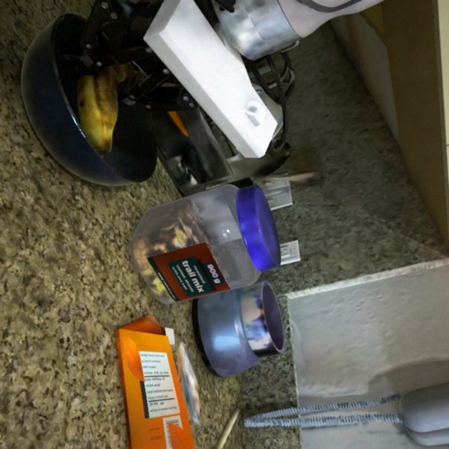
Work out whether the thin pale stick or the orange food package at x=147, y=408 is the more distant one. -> The thin pale stick.
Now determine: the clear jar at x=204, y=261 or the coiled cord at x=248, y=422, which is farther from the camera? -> the coiled cord
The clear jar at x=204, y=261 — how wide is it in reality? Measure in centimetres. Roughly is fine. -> Best guess: 14cm.
